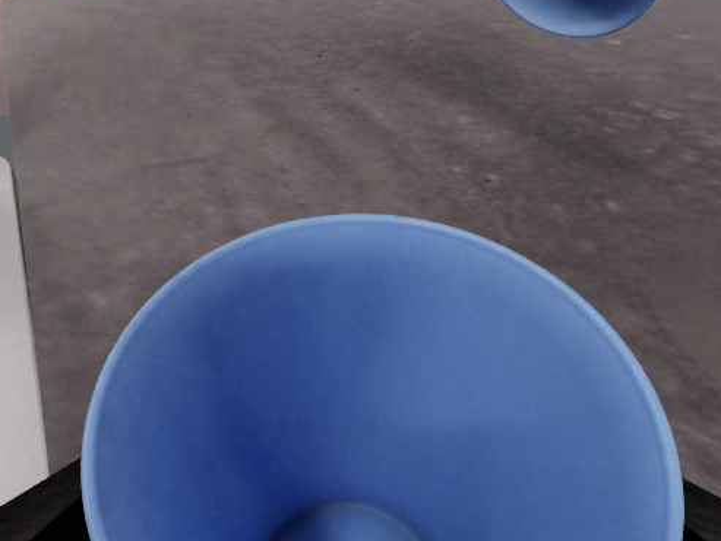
Q: Quick one: depth of the point at (414, 502) in centimeters? Tell me briefly.
A: The depth is 16.5 cm.
Q: what depth is the blue cup near (299, 468) at
Use centimeters. Tell me briefly.
A: 15.9 cm or so.
Q: The point at (237, 108) — depth in centimeters? Tell me briefly.
A: About 39.7 cm from the camera.
